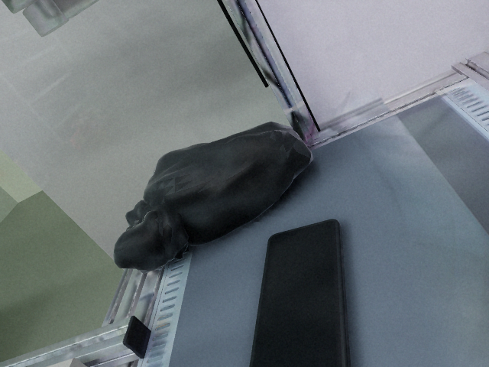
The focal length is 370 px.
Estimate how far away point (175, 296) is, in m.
0.41
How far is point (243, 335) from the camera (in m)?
0.32
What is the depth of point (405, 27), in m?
0.48
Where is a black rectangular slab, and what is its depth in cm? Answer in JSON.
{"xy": [307, 320], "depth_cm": 28.8}
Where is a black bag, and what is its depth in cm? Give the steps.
Pixel: (212, 181)
Edge pixels: (121, 234), (300, 138)
Apparent size = √((300 − 121)² + (234 − 138)²) = 203 px
Real size ≈ 23.7 cm
Depth = focal length × real size / apparent size = 370 × 23.7 / 203 = 43.2 cm
